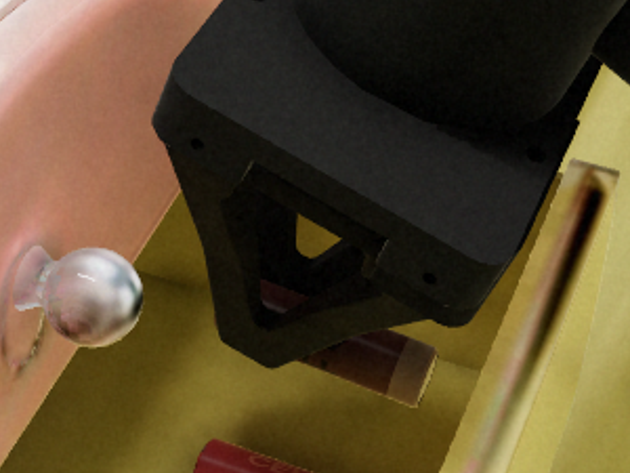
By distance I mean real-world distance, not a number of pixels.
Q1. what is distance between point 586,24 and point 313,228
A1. It comes to 15.7 centimetres.

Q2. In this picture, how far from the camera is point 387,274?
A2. It's 30.1 centimetres away.

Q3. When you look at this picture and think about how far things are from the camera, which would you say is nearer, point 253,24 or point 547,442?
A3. Closer: point 253,24

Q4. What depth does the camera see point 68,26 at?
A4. I'd estimate 29.2 centimetres.

